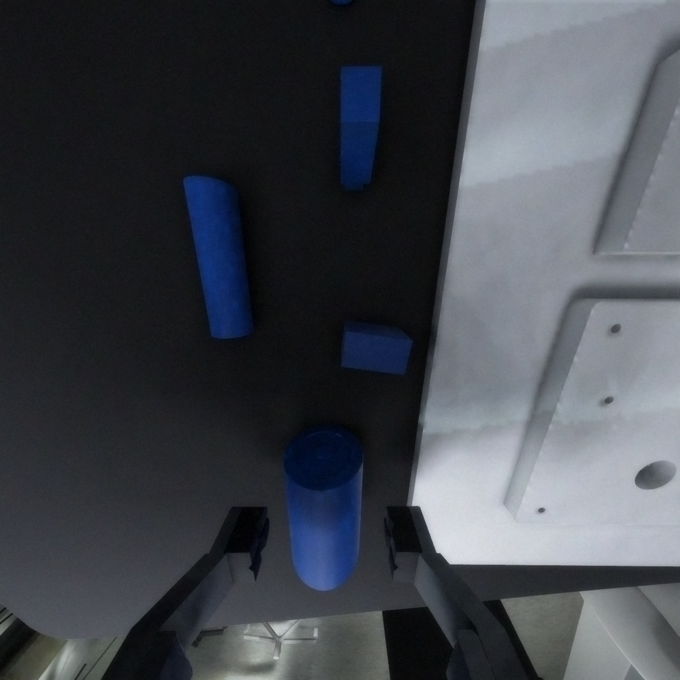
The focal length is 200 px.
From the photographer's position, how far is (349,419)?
0.333 feet

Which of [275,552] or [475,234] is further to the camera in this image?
[275,552]

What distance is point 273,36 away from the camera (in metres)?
0.06

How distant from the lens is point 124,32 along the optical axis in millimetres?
61

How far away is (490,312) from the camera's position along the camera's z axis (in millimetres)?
79

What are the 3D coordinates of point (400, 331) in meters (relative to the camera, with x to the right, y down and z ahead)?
(0.021, -0.003, 0.071)

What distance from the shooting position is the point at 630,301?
69 millimetres

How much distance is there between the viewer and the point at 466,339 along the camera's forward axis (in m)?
0.08

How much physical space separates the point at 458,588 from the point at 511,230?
0.12m

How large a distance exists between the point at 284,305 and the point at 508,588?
0.24 m

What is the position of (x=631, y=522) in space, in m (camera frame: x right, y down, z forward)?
(0.143, 0.090, 0.101)

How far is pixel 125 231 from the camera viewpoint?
77 mm

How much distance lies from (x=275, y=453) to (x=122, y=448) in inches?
3.16

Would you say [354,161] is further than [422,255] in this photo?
No

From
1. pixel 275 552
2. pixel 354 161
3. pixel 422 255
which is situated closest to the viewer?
pixel 354 161

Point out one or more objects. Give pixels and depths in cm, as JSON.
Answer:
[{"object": "slim blue cylinder", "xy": [219, 292], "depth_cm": 6.9}, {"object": "large blue cylinder", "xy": [329, 554], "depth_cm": 8.0}]

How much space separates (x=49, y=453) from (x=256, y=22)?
208mm

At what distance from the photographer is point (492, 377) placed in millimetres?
87
